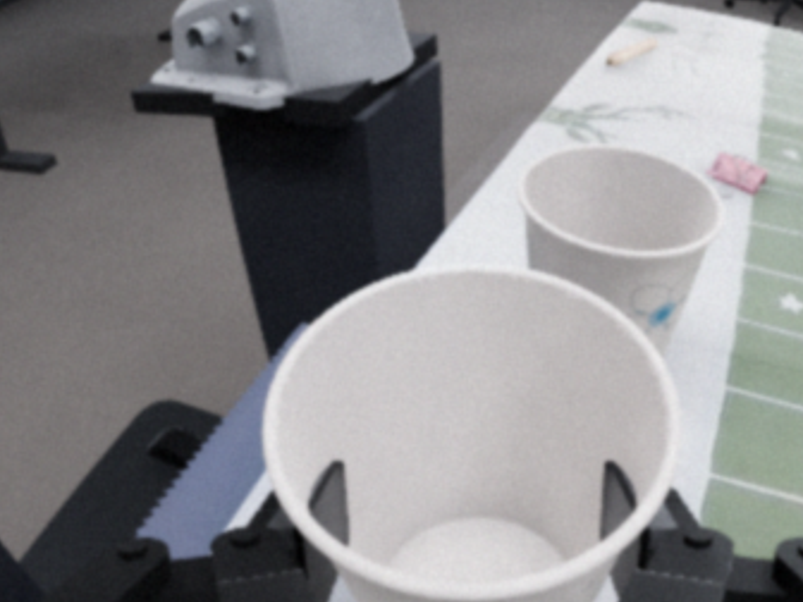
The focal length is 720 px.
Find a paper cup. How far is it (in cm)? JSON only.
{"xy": [426, 438], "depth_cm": 17.4}
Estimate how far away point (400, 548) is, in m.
0.188
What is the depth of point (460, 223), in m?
0.371
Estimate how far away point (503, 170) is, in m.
0.417
